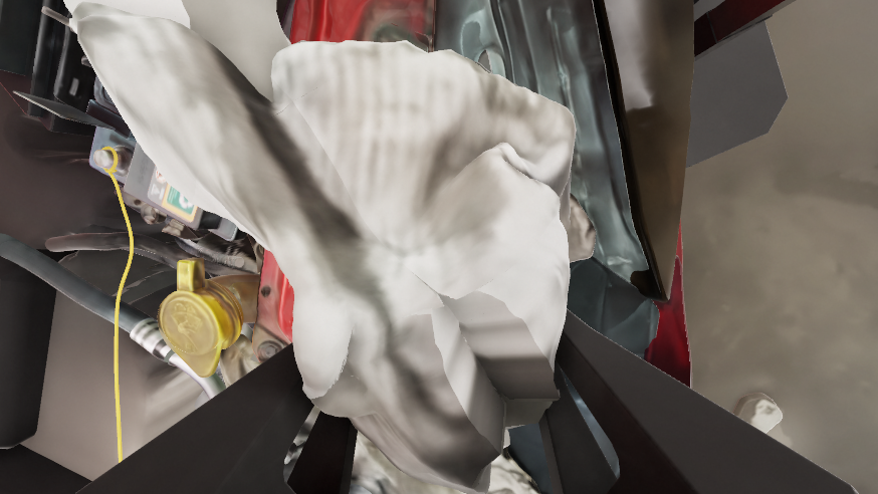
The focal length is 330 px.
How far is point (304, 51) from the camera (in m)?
0.065
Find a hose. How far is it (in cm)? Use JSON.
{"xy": [66, 278], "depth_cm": 38.0}
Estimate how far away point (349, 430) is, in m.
0.090
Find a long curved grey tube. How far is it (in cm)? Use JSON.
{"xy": [100, 242], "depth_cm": 34.6}
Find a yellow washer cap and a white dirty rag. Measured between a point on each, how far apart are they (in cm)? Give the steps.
Yellow washer cap: pixel (208, 361), depth ≈ 25.4 cm
White dirty rag: pixel (390, 179), depth ≈ 6.7 cm
Gap in the image plane ≈ 19.1 cm
Depth gap = 25.4 - 6.7 = 18.7 cm
Straight-line distance = √(gap in the image plane² + depth gap²) = √(19.1² + 18.7²) = 26.7 cm
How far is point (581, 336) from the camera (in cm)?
7.2
